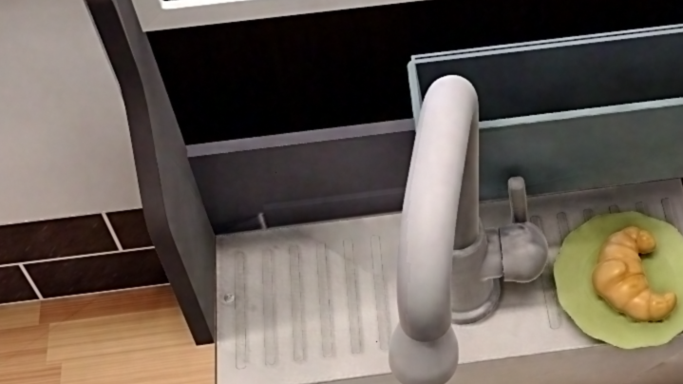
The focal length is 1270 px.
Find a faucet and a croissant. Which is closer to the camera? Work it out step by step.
Faucet: pixel (446, 108), depth ≈ 61.8 cm
Croissant: pixel (634, 289), depth ≈ 79.8 cm
Compare the depths: 61.8 < 79.8
Answer: faucet
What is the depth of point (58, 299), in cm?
83.3
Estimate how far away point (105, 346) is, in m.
0.812
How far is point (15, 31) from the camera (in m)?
0.627
